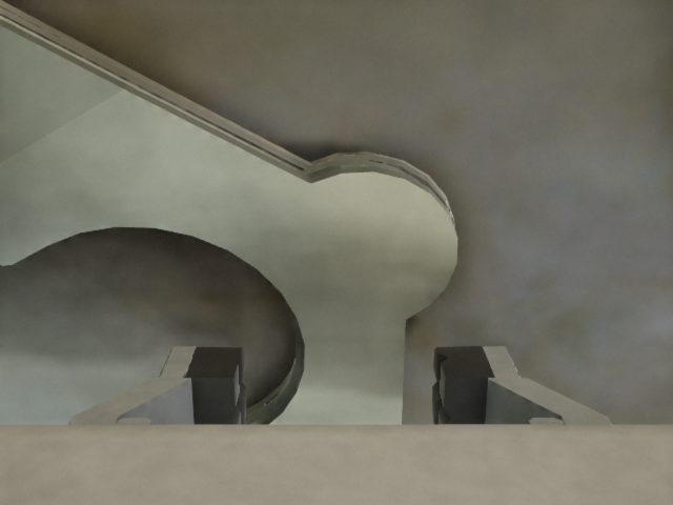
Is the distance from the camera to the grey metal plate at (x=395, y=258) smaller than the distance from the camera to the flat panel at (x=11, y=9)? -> No
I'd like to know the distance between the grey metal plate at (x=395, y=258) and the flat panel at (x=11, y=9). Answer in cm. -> About 8.1 centimetres
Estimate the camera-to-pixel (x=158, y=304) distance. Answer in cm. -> About 17.8 centimetres
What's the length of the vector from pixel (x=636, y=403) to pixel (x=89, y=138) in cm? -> About 14.1 centimetres
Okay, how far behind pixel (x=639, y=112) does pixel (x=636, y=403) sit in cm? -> About 4.6 centimetres
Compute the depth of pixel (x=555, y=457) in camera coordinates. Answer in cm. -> About 11.1 centimetres
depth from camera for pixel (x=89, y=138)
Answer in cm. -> About 14.1 centimetres
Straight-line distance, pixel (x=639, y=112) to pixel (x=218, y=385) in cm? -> About 9.5 centimetres
